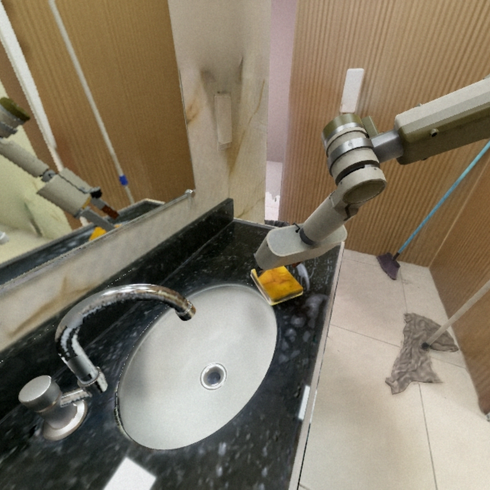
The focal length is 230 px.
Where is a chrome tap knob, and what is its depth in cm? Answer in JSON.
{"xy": [32, 392], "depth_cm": 26.7}
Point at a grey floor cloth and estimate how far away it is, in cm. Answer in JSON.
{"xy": [413, 370], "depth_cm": 118.7}
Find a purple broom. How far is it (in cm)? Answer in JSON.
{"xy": [384, 259], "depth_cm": 192.3}
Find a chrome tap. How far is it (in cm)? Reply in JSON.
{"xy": [57, 417], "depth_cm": 29.3}
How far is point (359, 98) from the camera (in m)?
1.56
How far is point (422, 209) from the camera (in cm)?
173.3
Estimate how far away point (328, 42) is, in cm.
147.7
